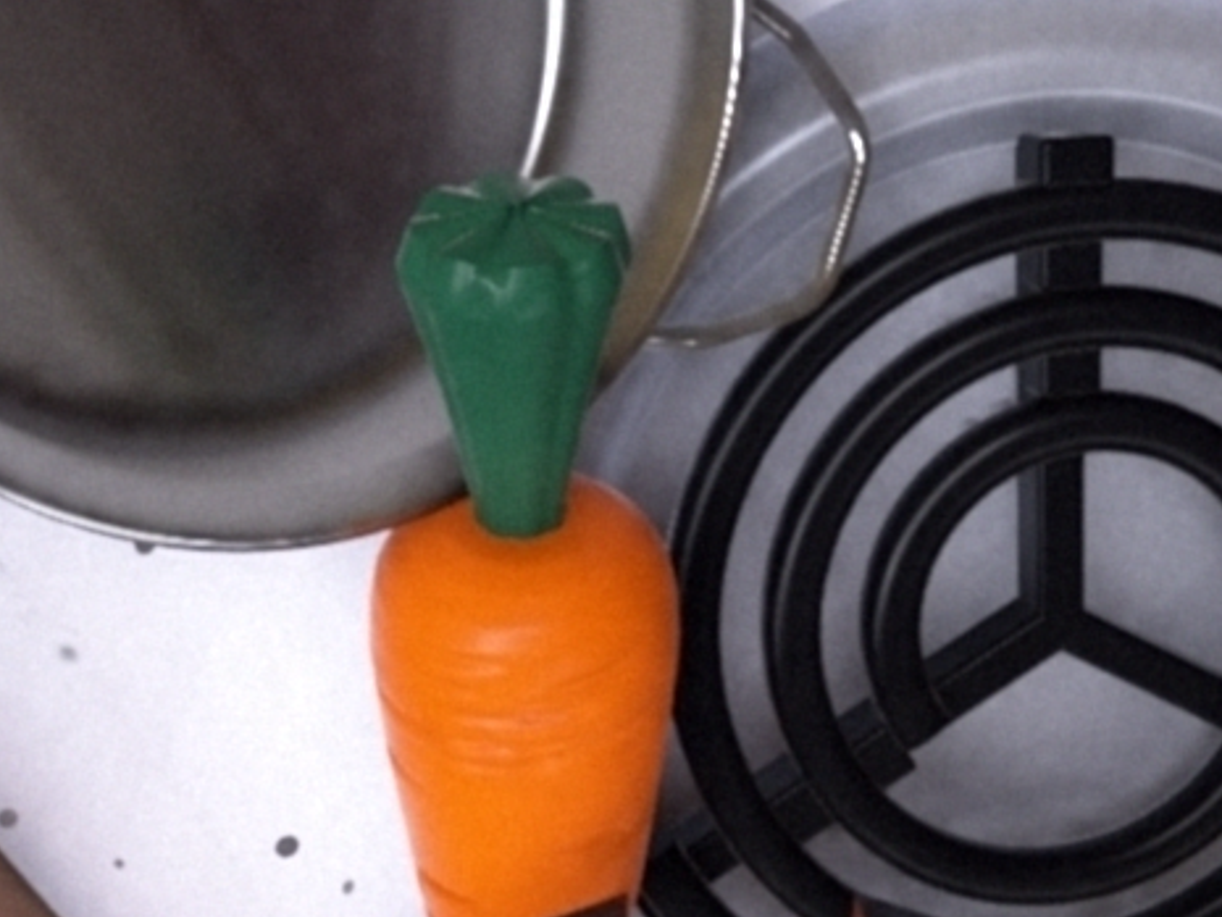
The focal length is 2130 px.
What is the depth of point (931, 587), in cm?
23.9
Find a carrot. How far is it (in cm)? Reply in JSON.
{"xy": [524, 308], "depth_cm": 16.9}
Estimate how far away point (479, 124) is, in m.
0.216
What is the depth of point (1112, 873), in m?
0.239
